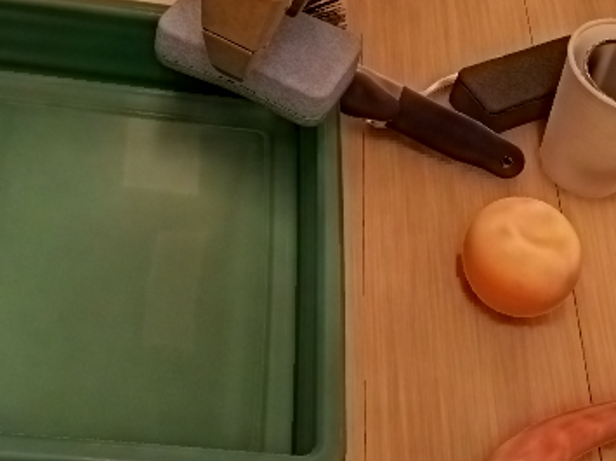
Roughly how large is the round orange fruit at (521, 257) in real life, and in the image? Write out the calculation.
Physical size ≈ 7.6 cm
Opposite edges: (462, 257), (583, 257)
Apparent size = 583 - 462 = 121 px
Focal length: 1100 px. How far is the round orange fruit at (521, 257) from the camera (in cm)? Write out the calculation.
Distance = focal length · physical size / apparent size = 1100 · 7.6 / 121 = 69.1 cm
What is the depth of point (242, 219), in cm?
73.0
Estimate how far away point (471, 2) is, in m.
0.94
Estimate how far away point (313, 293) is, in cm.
63.6
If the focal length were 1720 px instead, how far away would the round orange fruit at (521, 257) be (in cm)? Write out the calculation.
Distance = focal length · physical size / apparent size = 1720 · 7.6 / 121 = 108.0 cm
